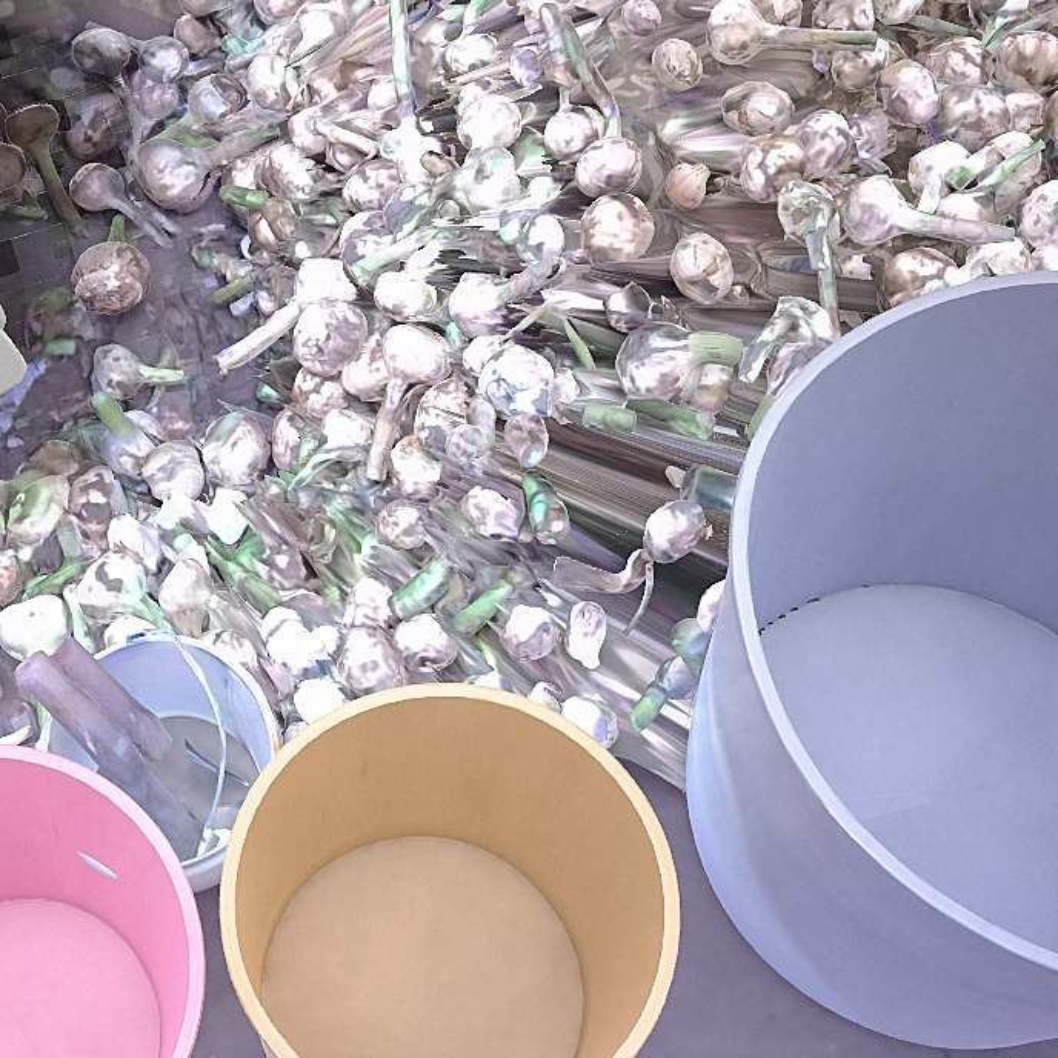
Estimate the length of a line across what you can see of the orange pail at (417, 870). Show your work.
True size ≈ 28.0 cm
Endpoints: (221, 870), (675, 870)
Size in pixels = 675 - 221 = 454 px
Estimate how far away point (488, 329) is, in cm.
145.5
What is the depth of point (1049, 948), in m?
1.454
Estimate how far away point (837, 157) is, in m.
1.410
